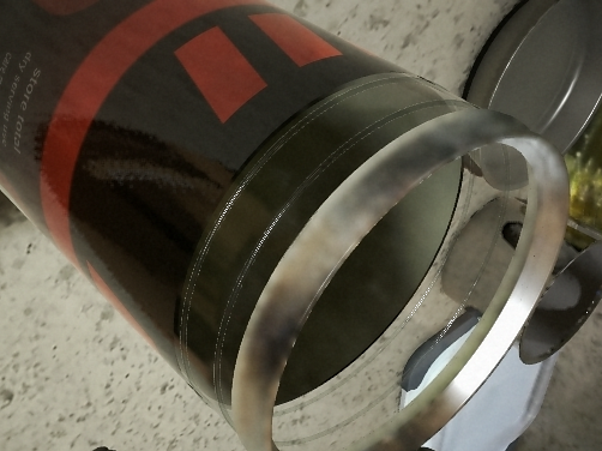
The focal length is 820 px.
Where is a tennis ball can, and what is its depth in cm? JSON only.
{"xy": [404, 218], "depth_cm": 18.8}
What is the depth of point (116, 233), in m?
0.146
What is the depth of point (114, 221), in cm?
14.6
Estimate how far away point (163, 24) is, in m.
0.154
